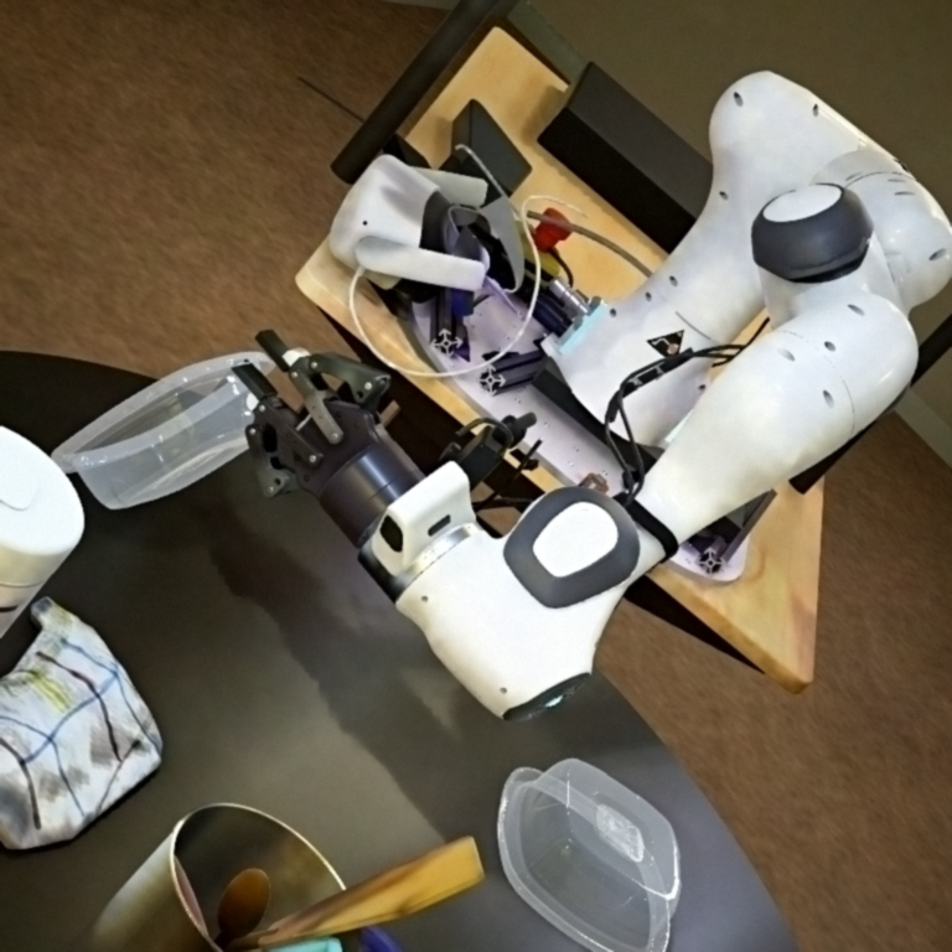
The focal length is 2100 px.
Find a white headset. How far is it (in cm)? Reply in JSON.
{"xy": [403, 243], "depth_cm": 212.2}
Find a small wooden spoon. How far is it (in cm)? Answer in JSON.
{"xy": [242, 896], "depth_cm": 115.3}
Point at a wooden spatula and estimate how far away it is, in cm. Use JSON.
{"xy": [398, 884], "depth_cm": 118.9}
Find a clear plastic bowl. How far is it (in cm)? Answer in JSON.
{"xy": [155, 440], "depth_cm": 158.0}
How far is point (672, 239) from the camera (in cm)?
291.1
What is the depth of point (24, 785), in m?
1.34
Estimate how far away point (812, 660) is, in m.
2.24
